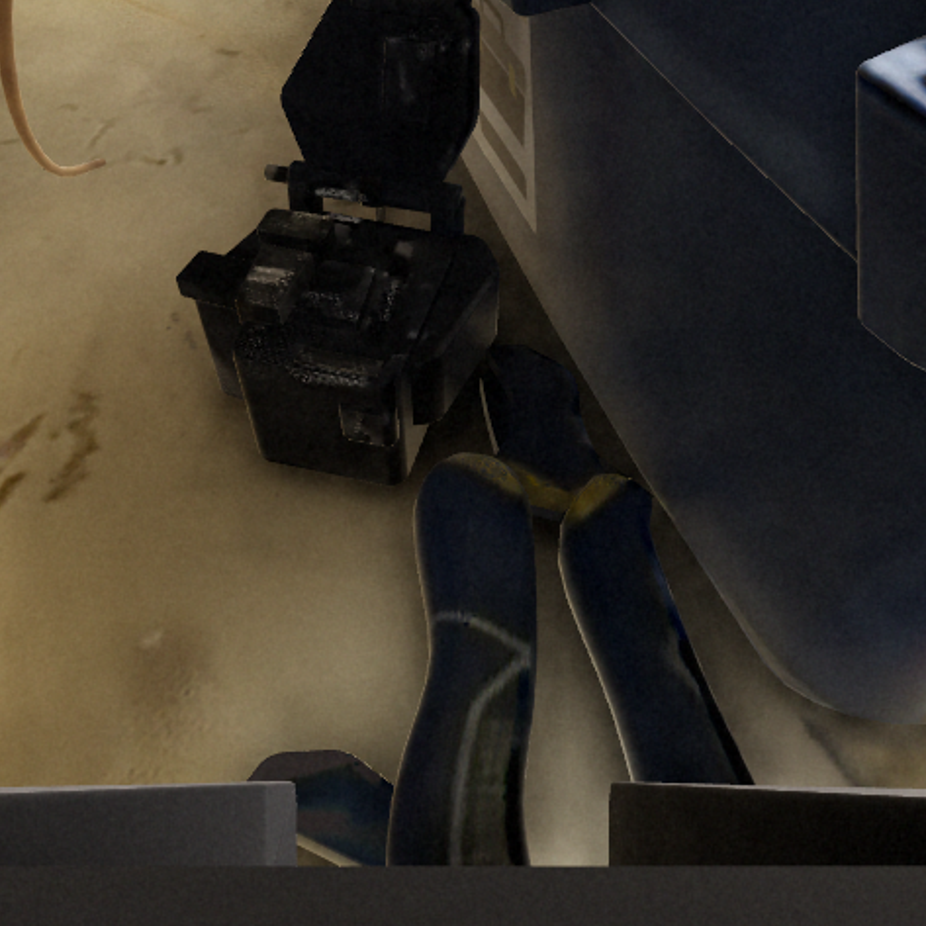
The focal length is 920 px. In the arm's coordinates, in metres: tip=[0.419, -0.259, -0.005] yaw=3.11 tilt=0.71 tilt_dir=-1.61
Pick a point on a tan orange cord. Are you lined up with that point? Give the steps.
Tan orange cord: pixel (8, 73)
Going straight down, the gripper lands at: (453, 909)
Offset right in the image ≈ -0.076 m
Offset up in the image ≈ 0.117 m
Image right, in the arm's axes = (cos(yaw), sin(yaw)) = (cos(3.11), sin(3.11)) = (-1.000, 0.032)
Image up, in the arm's axes = (-sin(yaw), cos(yaw)) = (-0.032, -1.000)
Move = offset right × image right + offset up × image up = -0.076 × (-1.000, 0.032) + 0.117 × (-0.032, -1.000) = (0.072, -0.119) m
Goal = tip + move = (0.419, -0.259) + (0.072, -0.119) = (0.491, -0.378) m
Distance to move = √(0.072² + (-0.119)²) = 0.139 m
Lined up (within 0.02 m)? 0.139 ≥ 0.02, so no
